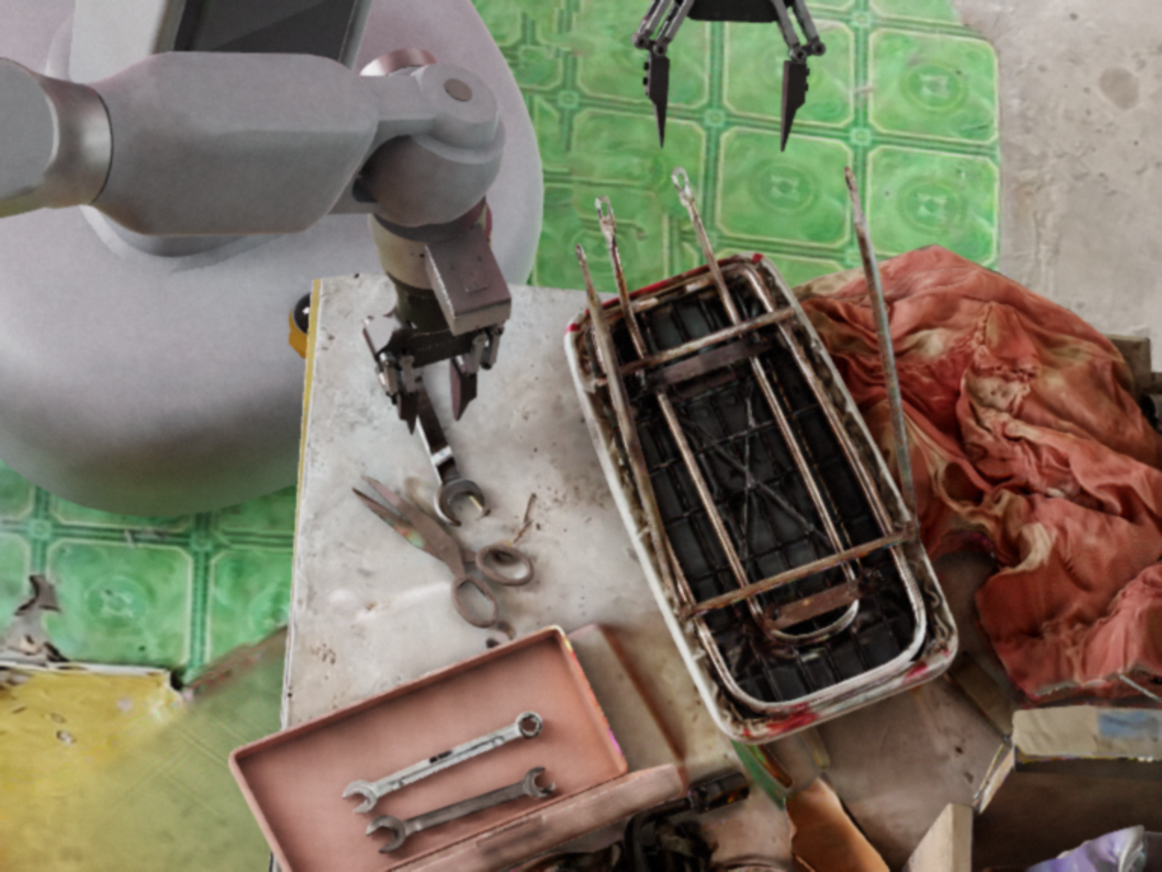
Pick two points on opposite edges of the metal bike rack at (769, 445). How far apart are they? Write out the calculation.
Physical size ≈ 36.5 cm
Edge pixels: (700, 216), (817, 723)
Size in pixels = sqrt((817 - 700)^2 + (723 - 216)^2) = 520 px
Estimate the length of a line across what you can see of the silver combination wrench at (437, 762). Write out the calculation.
Physical size ≈ 13.0 cm
Edge pixels: (364, 795), (539, 718)
Size in pixels = sqrt((539 - 364)^2 + (795 - 718)^2) = 191 px
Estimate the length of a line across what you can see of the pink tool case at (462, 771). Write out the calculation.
Physical size ≈ 24.2 cm
Edge pixels: (271, 847), (605, 716)
Size in pixels = sqrt((605 - 271)^2 + (847 - 716)^2) = 359 px
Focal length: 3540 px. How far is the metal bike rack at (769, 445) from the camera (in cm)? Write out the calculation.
Distance from the camera = focal length * physical size / size in pixels = 3540 * 36.5 / 520 = 248.5 cm
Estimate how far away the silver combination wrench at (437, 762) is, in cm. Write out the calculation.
Distance from the camera = focal length * physical size / size in pixels = 3540 * 13.0 / 191 = 240.9 cm
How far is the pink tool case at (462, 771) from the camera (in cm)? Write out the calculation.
Distance from the camera = focal length * physical size / size in pixels = 3540 * 24.2 / 359 = 238.6 cm
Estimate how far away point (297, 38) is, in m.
2.761
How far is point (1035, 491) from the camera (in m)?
2.459
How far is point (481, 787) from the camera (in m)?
2.358
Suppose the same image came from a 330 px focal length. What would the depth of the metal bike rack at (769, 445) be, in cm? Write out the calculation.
Distance from the camera = focal length * physical size / size in pixels = 330 * 36.5 / 520 = 23.2 cm
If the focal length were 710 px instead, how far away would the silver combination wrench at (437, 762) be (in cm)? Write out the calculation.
Distance from the camera = focal length * physical size / size in pixels = 710 * 13.0 / 191 = 48.3 cm
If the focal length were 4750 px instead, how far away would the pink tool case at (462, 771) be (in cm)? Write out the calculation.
Distance from the camera = focal length * physical size / size in pixels = 4750 * 24.2 / 359 = 320.2 cm
